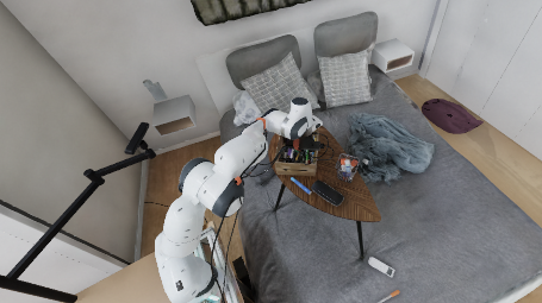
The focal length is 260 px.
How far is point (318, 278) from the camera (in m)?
1.39
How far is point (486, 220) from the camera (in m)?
1.51
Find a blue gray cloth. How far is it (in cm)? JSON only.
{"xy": [381, 159], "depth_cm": 179.6}
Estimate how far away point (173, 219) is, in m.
0.71
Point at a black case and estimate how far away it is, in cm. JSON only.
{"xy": [329, 195], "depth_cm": 117.2}
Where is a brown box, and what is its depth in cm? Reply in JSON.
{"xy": [285, 168], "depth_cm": 126.1}
